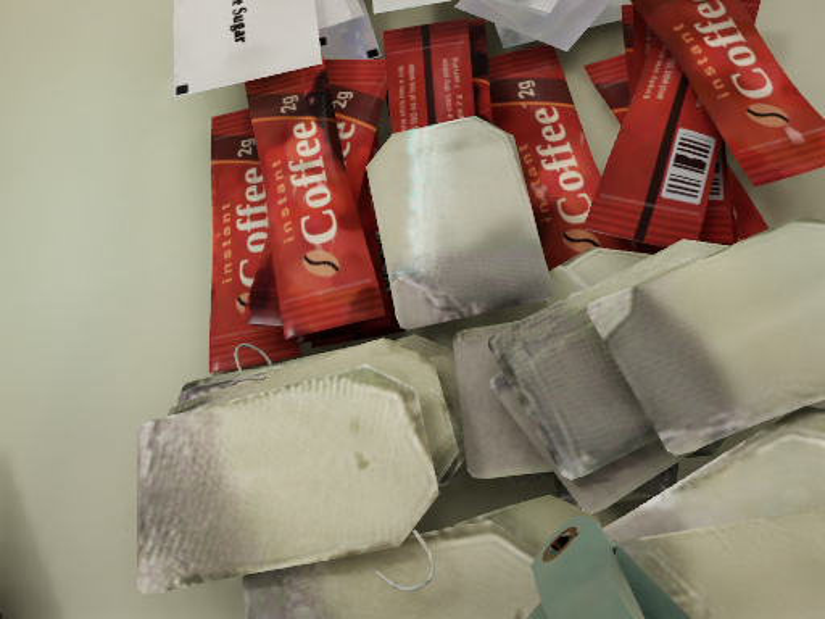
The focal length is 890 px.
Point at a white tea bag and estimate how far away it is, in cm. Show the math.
Location: (308, 473)
Opposite edges: (137, 479), (436, 477)
Size in the image = √((436 - 137)² + (479 - 477)²) = 299 px
True size ≈ 6.2 cm
Depth = focal length × true size / size in the image = 890 × 6.2 / 299 = 18.5 cm
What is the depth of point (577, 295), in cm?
19.6
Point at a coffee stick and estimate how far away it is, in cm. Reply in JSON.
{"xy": [721, 55], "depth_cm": 23.2}
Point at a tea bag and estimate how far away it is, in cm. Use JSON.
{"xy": [750, 319], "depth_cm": 18.1}
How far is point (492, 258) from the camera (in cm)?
21.1
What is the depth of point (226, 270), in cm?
25.3
